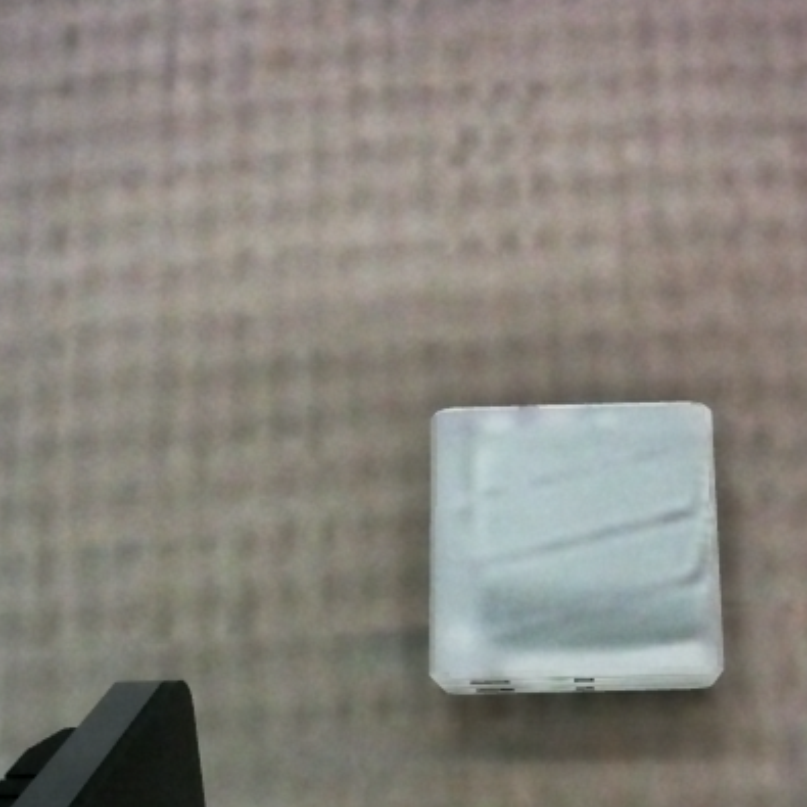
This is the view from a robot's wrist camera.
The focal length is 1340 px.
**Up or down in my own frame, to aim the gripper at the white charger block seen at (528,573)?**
Down.

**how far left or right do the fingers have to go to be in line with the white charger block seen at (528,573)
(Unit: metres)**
Left 0.010 metres.

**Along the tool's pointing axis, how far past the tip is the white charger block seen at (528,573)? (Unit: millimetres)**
85 millimetres.

